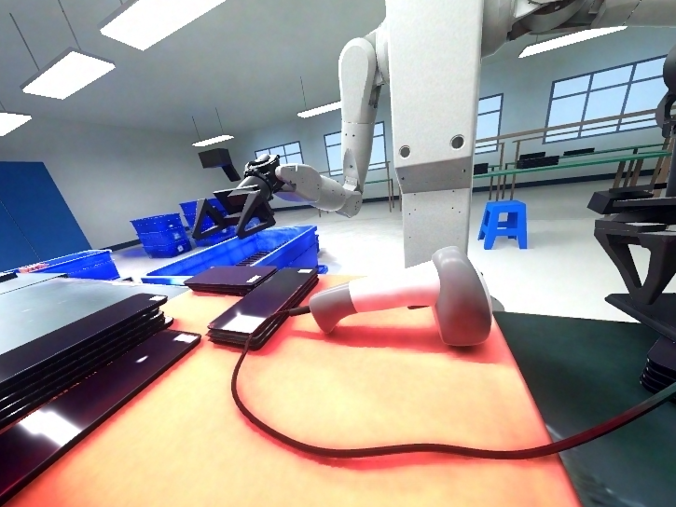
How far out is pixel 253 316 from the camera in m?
0.259

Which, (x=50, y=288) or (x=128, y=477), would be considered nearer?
(x=128, y=477)

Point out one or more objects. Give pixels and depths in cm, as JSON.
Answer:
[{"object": "black phone", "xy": [289, 280], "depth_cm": 34.2}, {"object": "black cord", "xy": [601, 428], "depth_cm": 11.0}]

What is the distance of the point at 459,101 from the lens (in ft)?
1.509

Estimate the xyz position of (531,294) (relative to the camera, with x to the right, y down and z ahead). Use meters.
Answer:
(1.408, 0.297, 1.508)

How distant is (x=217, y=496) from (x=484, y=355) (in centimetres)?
21.8

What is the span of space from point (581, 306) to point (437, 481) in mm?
1947

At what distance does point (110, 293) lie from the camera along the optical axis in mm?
639

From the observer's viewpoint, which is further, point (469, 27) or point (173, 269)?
point (173, 269)

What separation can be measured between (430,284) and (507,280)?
205.2 cm

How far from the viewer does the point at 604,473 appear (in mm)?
147

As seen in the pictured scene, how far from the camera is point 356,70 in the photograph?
618mm

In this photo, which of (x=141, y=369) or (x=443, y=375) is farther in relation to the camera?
(x=141, y=369)

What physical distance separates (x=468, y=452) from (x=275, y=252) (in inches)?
28.70

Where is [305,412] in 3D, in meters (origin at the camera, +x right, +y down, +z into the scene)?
(-0.024, 0.123, 0.166)

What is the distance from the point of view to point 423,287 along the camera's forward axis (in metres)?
0.184

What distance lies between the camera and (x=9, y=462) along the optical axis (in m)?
0.158

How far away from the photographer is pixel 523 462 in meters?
0.119
